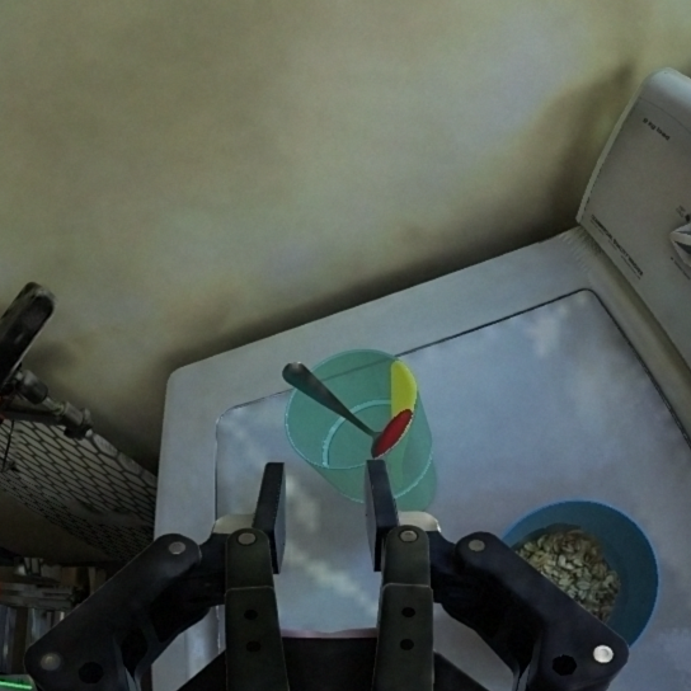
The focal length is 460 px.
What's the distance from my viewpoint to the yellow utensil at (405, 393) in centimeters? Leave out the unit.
24.9
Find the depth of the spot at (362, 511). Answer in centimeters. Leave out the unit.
37.6
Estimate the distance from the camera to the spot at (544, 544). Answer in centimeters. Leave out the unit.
28.3
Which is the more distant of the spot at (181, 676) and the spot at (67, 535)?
spot at (67, 535)
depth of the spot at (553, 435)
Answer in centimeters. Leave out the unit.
36.0
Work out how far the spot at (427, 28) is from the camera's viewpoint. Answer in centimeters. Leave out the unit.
35.2
